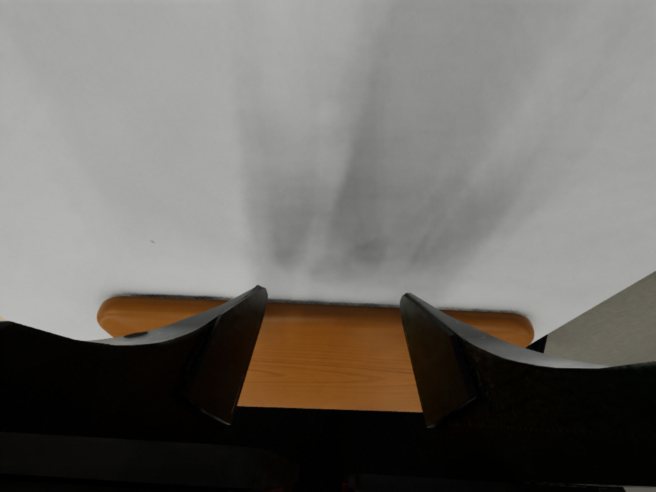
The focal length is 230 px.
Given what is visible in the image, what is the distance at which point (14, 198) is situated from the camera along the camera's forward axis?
13.0 centimetres

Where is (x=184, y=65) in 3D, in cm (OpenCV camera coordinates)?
(-5.5, -6.9, 8.9)

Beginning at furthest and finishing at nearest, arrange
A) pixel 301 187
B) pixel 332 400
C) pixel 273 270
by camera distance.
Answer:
pixel 332 400
pixel 273 270
pixel 301 187

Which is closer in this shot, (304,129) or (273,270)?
(304,129)

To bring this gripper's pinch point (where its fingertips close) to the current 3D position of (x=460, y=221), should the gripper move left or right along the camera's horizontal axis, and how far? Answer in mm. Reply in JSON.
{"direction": "right", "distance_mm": 74}

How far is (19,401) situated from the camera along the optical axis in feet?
0.115

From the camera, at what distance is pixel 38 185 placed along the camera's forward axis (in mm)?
124

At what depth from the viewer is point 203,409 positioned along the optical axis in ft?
0.266

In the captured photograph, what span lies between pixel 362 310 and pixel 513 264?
0.359 feet

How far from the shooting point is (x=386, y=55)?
8.6 centimetres

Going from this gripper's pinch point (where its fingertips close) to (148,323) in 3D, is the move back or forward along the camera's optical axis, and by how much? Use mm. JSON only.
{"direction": "forward", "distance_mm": 45}

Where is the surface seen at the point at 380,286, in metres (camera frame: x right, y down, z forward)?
(0.040, 0.031, 0.176)

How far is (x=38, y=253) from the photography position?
159mm

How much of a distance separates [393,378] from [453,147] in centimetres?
24.3

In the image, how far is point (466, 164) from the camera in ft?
0.368

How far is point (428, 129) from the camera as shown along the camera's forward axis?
102 millimetres

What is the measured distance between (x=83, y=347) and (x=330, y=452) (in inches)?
50.66

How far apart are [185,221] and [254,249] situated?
0.140 ft

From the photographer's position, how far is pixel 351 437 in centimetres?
105.6

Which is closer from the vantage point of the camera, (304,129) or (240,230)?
(304,129)

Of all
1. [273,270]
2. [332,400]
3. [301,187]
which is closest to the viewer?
[301,187]

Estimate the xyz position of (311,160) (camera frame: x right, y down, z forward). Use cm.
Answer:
(-0.8, -4.1, 11.3)

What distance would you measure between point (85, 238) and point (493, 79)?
0.235 meters

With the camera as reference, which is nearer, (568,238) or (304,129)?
(304,129)

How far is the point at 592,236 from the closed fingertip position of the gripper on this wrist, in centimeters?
16.0

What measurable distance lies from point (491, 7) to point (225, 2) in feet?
0.289

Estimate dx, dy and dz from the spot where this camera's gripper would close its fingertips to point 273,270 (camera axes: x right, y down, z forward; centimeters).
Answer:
(-4.1, -0.8, 2.6)
